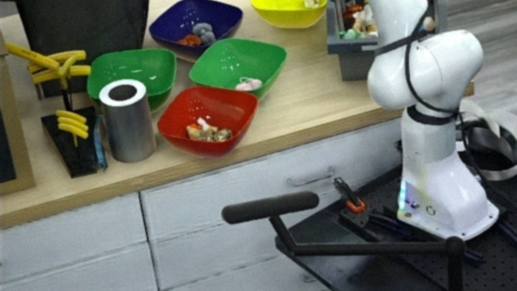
Not the length, the width: how wide is the silver cylinder seen at (127, 136) (meters)? Return JSON.
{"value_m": 0.10}
How long is the silver cylinder seen at (127, 136), measured along its longest visible side (meters)? Return JSON.
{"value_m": 0.18}
Between the headset seen at (494, 126) and the green bowl seen at (242, 57), what's the distance (meters)? Return JSON.
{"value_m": 0.63}
